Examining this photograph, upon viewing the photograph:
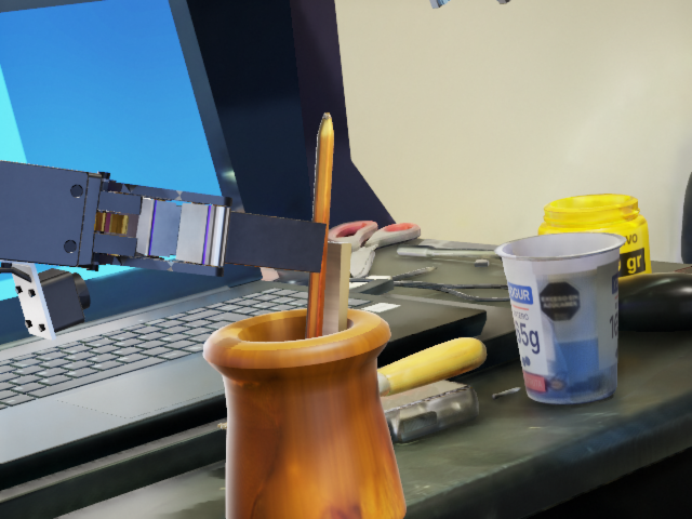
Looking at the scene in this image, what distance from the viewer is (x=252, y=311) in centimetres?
113.4

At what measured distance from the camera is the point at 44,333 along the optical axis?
28.56 inches

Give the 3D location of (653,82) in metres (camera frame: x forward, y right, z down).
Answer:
(2.254, 0.417, -0.239)

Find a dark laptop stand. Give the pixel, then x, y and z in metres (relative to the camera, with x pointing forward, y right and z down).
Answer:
(130, 474), at (0.882, -0.114, 0.114)

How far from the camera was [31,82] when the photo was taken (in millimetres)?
1148

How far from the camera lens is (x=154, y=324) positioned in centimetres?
112.7

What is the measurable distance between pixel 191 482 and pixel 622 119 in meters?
1.434

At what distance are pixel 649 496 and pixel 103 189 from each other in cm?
38.6

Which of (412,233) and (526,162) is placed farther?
(526,162)

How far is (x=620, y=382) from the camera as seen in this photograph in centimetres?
99.9

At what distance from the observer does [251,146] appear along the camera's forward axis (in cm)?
159.0

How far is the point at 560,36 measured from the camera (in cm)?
213.1

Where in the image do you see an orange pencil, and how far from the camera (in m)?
(316, 304), 0.804 m

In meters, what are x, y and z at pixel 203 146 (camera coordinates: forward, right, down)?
(1.227, -0.105, -0.083)

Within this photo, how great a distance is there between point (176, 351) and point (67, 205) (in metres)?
0.363

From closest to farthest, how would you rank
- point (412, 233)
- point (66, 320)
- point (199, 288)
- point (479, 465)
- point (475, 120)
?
point (66, 320) → point (479, 465) → point (199, 288) → point (412, 233) → point (475, 120)

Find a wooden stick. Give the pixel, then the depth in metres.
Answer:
(338, 303), 0.797 metres

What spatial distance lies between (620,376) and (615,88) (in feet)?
4.090

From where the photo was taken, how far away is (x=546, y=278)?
939 mm

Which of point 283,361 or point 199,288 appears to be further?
point 199,288
